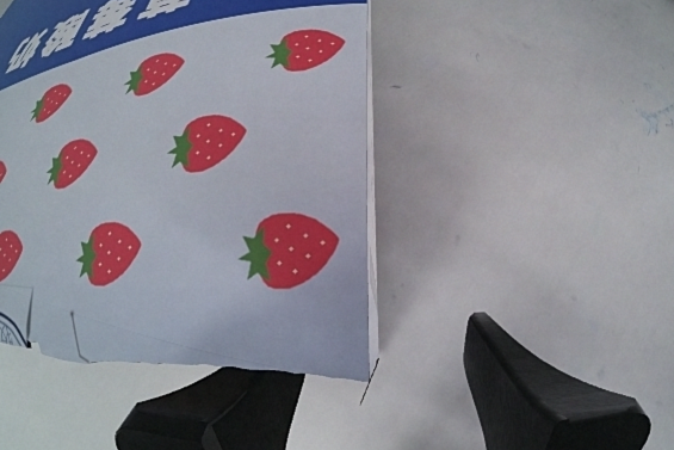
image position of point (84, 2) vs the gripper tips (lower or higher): higher
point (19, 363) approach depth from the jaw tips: 1.4 inches
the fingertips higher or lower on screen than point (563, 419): higher
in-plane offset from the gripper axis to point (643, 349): 6.6 inches to the right; 2.2 inches down
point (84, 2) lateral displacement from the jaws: 5.2 inches to the left
